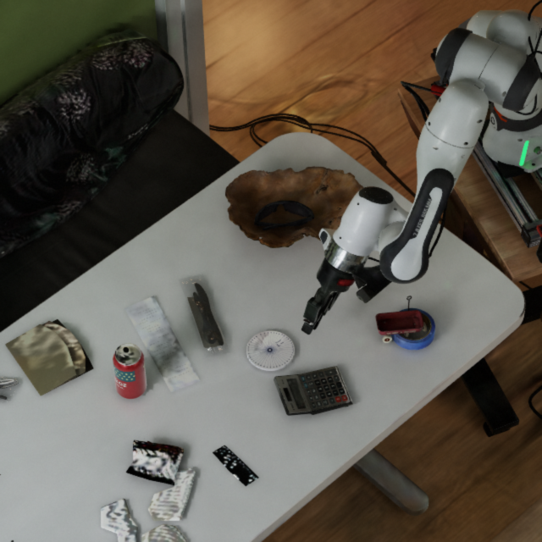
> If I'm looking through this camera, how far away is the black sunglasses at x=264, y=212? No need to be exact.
approximately 4.7 meters
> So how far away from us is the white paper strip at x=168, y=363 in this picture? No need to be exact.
approximately 4.5 meters
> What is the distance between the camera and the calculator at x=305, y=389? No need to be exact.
approximately 4.4 meters
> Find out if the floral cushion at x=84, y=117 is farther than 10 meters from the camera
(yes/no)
no
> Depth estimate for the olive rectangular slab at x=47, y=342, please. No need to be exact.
approximately 4.5 meters
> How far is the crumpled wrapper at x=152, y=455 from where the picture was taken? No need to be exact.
approximately 4.3 meters
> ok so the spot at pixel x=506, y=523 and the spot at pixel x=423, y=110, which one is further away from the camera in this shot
the spot at pixel x=506, y=523
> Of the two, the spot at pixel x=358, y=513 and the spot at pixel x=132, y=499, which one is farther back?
the spot at pixel x=358, y=513
